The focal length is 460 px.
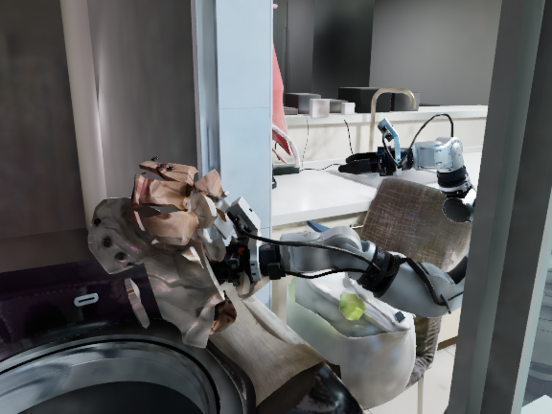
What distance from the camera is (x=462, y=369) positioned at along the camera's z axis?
421 millimetres

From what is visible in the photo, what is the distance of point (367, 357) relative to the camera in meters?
1.082

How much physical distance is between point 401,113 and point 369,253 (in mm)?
1856

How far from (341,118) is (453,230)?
38.54 inches

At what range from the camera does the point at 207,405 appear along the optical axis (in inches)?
27.05

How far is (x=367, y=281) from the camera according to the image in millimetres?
627

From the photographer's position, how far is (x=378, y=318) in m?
1.082

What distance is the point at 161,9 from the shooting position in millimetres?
1153

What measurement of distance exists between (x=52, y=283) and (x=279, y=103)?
0.729 meters

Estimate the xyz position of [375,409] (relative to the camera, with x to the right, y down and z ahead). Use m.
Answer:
(0.391, 0.799, 1.785)

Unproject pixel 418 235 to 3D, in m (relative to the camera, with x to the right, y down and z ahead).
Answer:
(0.454, 0.090, 1.439)

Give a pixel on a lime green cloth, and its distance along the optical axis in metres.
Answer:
(350, 310), 1.065 metres

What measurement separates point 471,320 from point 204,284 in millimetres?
338

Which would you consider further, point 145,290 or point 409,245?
point 409,245

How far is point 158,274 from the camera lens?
0.612 m

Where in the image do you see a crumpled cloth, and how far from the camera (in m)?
(177, 283), 0.611 m

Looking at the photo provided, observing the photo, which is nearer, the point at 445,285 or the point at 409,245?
the point at 445,285

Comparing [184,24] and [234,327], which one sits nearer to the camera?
[234,327]

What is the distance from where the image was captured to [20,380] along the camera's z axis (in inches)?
31.22
